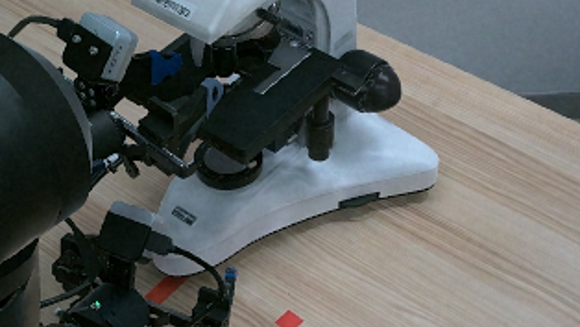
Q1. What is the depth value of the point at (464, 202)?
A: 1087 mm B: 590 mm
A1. A: 1087 mm

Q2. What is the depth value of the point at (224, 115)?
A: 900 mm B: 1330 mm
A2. A: 900 mm

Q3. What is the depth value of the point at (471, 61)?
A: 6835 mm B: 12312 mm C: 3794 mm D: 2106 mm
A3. D: 2106 mm

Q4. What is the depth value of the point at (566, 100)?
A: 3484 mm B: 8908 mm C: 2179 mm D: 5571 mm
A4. C: 2179 mm

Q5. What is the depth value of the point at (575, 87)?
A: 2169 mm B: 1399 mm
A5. A: 2169 mm

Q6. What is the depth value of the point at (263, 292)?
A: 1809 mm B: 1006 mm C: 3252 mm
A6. B: 1006 mm

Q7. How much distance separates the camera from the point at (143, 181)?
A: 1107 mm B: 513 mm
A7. A: 1107 mm

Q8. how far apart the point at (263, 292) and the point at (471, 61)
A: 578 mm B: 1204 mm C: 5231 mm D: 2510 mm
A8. B: 1204 mm

